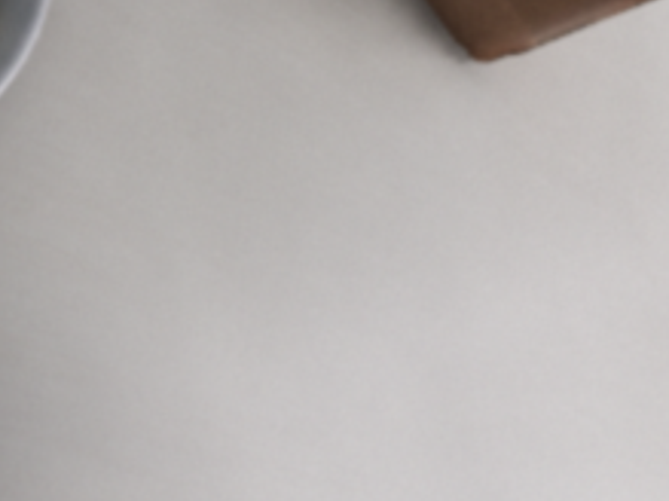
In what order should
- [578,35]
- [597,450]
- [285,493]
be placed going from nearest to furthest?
[285,493]
[597,450]
[578,35]

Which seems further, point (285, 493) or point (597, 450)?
point (597, 450)

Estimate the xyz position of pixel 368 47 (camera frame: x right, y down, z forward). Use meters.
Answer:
(0.011, -0.069, 0.580)

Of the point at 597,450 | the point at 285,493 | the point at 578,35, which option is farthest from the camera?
the point at 578,35

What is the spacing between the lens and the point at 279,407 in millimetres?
481

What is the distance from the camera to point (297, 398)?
48.9 cm

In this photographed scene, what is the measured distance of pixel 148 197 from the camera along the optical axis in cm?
46.4

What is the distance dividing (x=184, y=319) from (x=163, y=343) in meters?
0.012

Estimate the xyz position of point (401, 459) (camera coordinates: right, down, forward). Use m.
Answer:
(0.021, 0.064, 0.520)

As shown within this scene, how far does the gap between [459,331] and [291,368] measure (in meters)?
0.095

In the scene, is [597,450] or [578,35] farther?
[578,35]

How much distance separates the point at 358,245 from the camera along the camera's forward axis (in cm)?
53.8

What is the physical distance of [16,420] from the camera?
15.88 inches

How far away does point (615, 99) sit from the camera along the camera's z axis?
732 mm

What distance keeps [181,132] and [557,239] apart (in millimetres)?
209

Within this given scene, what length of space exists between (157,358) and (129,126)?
0.066 metres

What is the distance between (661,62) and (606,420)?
22.3 cm

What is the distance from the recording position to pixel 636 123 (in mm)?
742

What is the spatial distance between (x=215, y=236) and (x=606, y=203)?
25.5 centimetres

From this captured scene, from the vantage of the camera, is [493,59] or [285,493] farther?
[493,59]

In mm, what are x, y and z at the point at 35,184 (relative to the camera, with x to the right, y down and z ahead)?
(-74, -17, 432)

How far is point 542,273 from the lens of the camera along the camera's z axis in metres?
0.628

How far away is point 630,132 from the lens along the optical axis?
0.733 m
